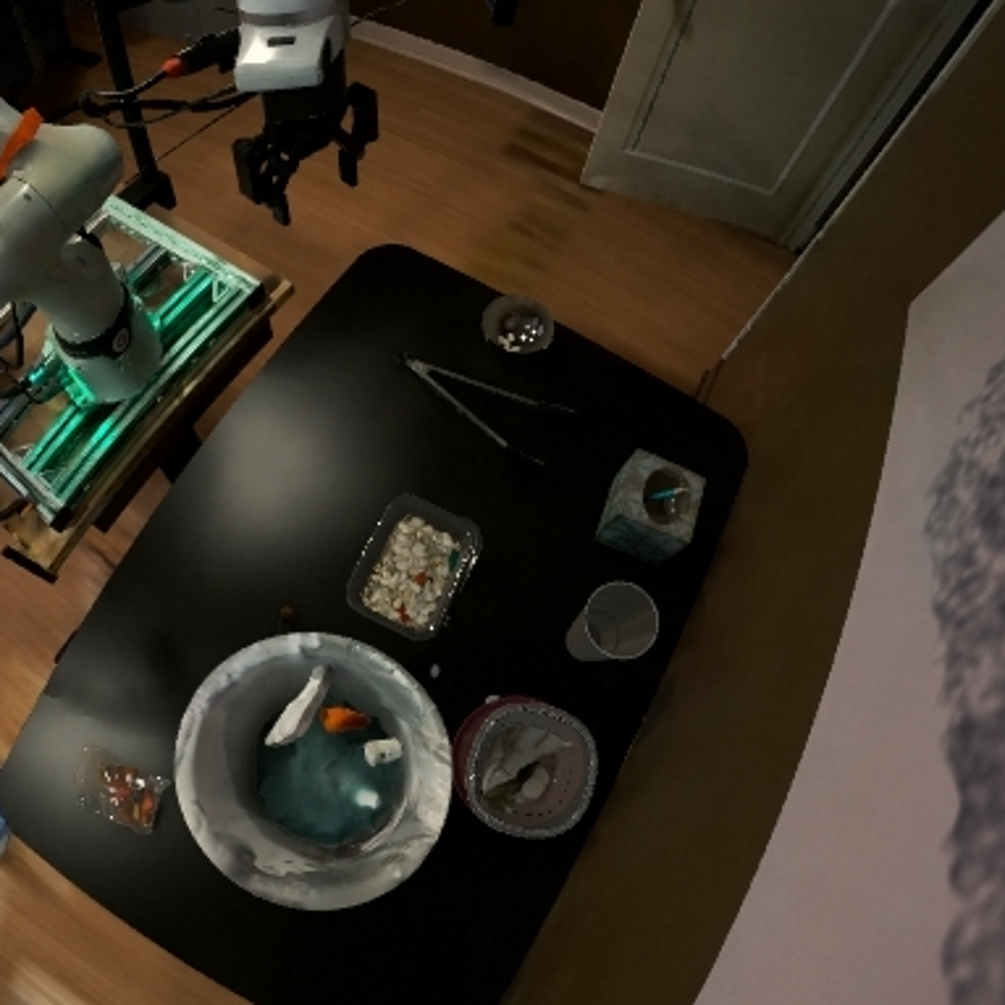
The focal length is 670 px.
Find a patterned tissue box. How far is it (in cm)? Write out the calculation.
Pixel: (633, 484)
Endpoints: (609, 491), (695, 525)
Size in the image = √((695 − 609)² + (525 − 491)²) = 92 px
True size ≈ 13.6 cm
Depth = focal length × true size / size in the image = 670 × 13.6 / 92 = 99.0 cm
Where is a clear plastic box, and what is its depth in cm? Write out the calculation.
Pixel: (439, 617)
Endpoints: (386, 626), (445, 509)
Size in the image = √((445 − 386)² + (626 − 509)²) = 131 px
True size ≈ 18.5 cm
Depth = focal length × true size / size in the image = 670 × 18.5 / 131 = 94.6 cm
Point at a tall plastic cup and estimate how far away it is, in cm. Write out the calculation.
Pixel: (623, 623)
Endpoints: (575, 621), (658, 621)
Size in the image = 658 − 575 = 83 px
True size ≈ 10.7 cm
Depth = focal length × true size / size in the image = 670 × 10.7 / 83 = 86.4 cm
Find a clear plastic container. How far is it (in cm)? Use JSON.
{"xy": [562, 788], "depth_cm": 86.1}
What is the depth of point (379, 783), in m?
0.71
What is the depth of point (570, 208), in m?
2.23
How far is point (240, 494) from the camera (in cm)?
94.3
